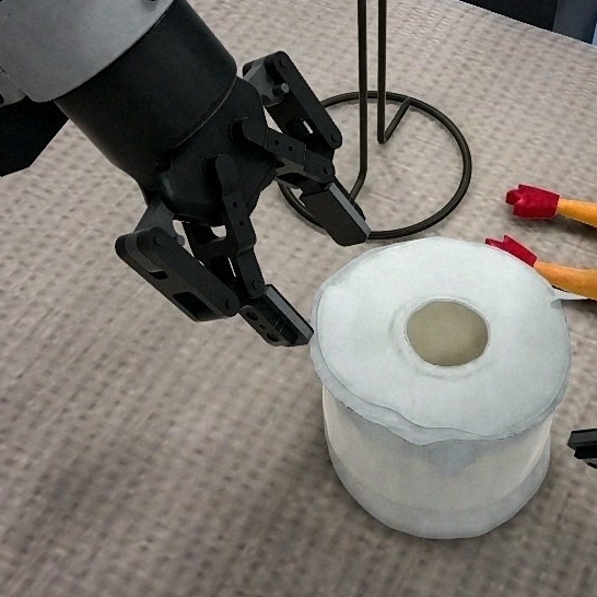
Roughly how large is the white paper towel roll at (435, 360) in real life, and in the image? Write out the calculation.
Actual size ~ 15.5 cm
Edges: (399, 530), (462, 240)
Apparent size = sqrt((462 - 399)**2 + (530 - 240)**2) = 297 px
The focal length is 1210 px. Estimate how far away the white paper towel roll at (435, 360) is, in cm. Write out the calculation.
Distance from the camera = focal length * actual size / apparent size = 1210 * 15.5 / 297 = 63.1 cm
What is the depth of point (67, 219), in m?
0.76
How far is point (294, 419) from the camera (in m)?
0.68
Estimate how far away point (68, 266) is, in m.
0.73
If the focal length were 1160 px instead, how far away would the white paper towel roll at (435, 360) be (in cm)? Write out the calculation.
Distance from the camera = focal length * actual size / apparent size = 1160 * 15.5 / 297 = 60.5 cm
